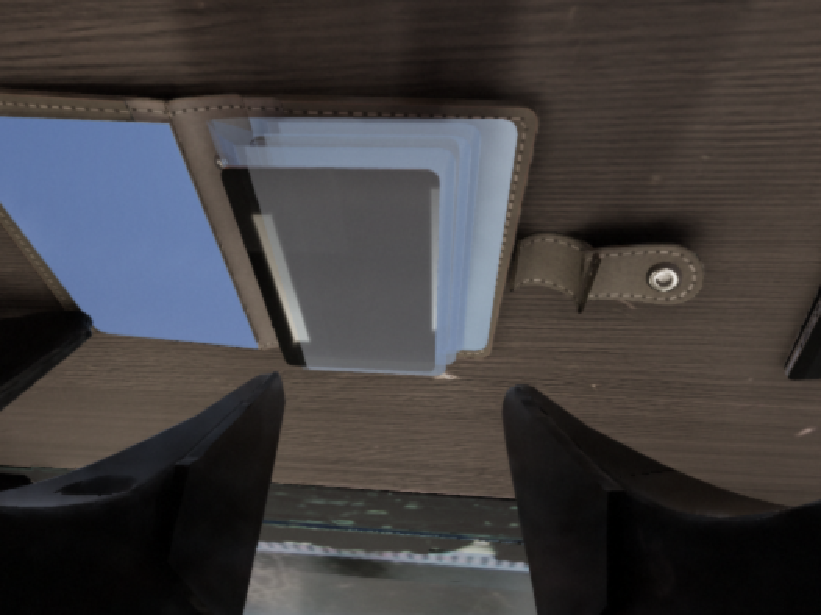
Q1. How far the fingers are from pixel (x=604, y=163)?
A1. About 7.7 cm

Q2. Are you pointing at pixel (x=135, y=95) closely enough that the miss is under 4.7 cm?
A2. No

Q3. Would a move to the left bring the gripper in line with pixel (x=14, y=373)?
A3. Yes

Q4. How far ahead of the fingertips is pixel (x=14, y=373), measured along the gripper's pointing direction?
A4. About 2.6 cm

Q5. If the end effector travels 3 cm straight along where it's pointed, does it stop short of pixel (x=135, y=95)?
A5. Yes

